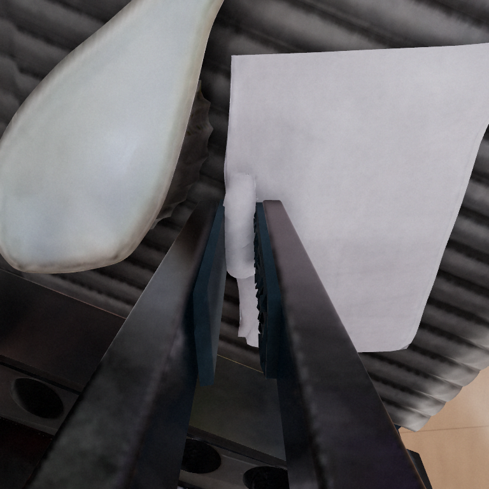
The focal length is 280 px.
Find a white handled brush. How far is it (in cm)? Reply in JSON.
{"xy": [121, 153], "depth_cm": 6.7}
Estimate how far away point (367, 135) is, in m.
0.08
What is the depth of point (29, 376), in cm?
17.6
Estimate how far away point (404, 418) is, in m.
0.13
